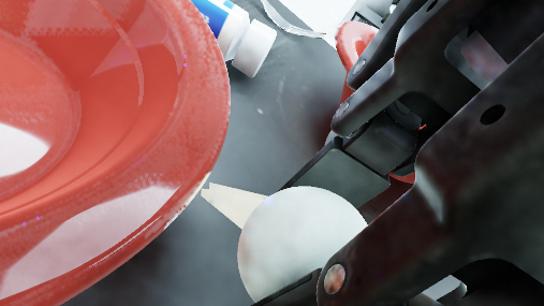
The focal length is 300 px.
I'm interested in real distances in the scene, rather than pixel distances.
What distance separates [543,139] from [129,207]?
63mm

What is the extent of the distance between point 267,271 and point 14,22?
14.6 cm

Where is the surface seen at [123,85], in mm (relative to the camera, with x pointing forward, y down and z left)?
(114, -26, 58)

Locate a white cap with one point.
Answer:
(261, 42)

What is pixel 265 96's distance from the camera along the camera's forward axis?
0.210 meters

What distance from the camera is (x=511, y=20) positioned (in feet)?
0.158

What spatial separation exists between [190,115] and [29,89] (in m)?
0.081

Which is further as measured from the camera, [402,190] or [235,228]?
[402,190]

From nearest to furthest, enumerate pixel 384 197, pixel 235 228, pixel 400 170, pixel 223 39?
pixel 400 170
pixel 235 228
pixel 223 39
pixel 384 197

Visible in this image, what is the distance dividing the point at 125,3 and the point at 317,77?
18.1 cm

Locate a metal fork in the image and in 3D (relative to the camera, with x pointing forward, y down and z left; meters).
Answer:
(299, 31), at (0.301, -0.116, -0.025)

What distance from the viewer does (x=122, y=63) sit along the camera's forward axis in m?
0.119

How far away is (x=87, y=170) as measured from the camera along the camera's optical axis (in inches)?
3.09

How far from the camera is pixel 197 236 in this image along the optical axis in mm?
117

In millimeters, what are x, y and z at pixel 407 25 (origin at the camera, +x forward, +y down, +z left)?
(66, -26, -28)

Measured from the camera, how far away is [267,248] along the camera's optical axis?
0.071 m

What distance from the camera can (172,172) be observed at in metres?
0.069

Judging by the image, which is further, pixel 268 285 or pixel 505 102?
pixel 268 285

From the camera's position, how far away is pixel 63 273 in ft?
0.149
